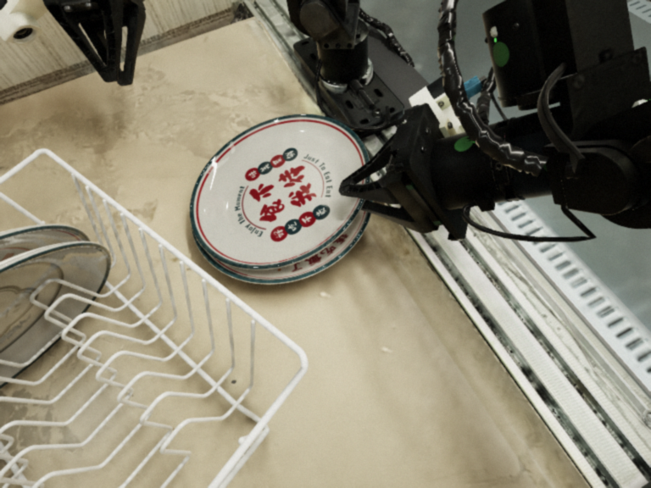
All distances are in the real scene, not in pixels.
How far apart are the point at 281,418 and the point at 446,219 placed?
0.721ft

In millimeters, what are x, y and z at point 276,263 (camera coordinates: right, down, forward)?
(-45, 18, 361)

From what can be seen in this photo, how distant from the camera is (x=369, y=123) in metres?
0.470

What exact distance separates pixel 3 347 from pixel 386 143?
0.388m

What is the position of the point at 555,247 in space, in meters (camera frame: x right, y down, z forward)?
(0.234, 0.004, 0.396)

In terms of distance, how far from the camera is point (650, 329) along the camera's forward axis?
1.145 feet

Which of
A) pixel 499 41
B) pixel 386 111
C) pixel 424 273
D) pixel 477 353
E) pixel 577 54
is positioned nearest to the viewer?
pixel 577 54

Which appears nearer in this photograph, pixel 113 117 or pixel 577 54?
pixel 577 54

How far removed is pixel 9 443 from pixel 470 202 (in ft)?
1.370

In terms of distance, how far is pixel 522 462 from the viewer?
1.008ft

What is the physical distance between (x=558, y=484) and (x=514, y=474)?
31 mm

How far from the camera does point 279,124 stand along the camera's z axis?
18.14 inches

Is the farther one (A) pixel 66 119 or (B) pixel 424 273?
(A) pixel 66 119

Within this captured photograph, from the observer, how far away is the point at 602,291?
1.212 feet

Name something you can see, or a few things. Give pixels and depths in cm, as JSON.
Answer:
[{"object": "white dish rack", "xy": [230, 469], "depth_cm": 22.1}, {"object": "white plate", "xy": [303, 160], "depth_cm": 44.3}]

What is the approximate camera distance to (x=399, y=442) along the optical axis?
32.1 cm

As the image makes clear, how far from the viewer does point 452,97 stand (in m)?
0.211

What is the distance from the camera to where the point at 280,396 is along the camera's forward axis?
23.6 centimetres
